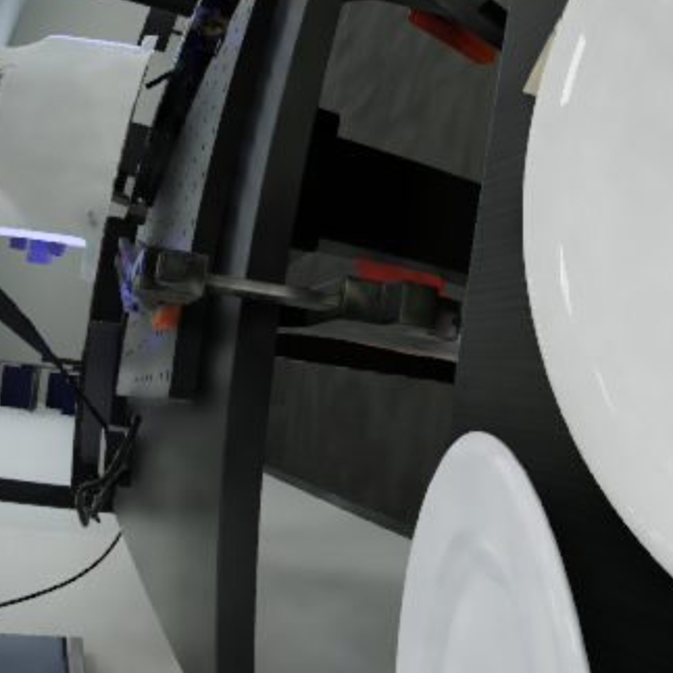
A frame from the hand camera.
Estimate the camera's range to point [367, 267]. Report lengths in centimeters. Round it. 34 centimeters.
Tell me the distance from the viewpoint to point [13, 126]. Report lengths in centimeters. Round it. 37 centimeters.
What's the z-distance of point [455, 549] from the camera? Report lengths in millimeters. 172 millimeters.
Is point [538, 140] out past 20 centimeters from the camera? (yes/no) No.
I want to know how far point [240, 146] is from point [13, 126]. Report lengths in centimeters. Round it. 15 centimeters.
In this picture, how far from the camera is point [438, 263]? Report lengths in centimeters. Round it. 47 centimeters.
